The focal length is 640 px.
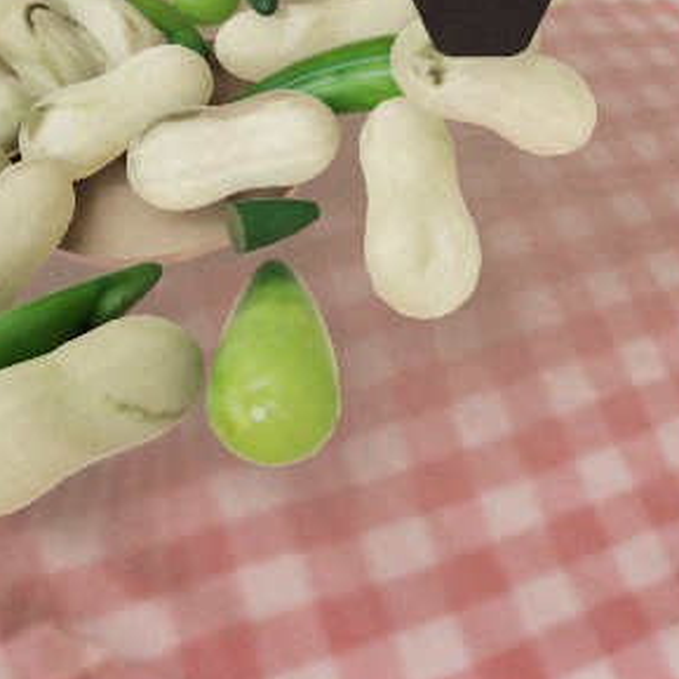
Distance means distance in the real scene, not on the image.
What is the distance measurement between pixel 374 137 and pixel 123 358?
5.0 centimetres

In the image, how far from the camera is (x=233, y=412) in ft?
0.207

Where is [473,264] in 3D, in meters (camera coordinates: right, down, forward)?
(0.017, -0.009, 0.078)

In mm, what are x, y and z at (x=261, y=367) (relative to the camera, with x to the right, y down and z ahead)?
(-8, 3, 63)

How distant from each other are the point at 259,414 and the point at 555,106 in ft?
0.205

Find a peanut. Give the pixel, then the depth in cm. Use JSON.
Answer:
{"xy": [466, 90], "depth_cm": 8.4}

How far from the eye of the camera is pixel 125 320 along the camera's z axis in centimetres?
7.1

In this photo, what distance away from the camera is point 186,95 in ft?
0.332

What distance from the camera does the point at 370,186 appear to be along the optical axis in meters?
0.091

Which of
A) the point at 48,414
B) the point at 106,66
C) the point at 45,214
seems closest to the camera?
the point at 48,414

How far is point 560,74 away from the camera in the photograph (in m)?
0.087

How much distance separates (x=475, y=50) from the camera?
0.225 feet

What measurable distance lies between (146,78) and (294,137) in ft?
0.093

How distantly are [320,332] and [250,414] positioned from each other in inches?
0.56

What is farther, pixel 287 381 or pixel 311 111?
pixel 311 111

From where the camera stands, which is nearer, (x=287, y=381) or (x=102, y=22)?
(x=287, y=381)

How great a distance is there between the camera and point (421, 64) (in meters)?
0.083

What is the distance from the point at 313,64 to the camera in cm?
10.3
